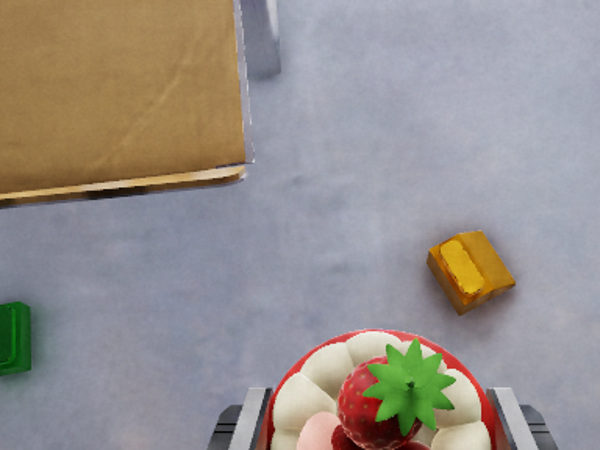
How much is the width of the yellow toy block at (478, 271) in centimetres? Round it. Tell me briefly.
3cm or so.
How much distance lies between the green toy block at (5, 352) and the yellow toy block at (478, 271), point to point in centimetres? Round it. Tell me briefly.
Estimated: 22cm.
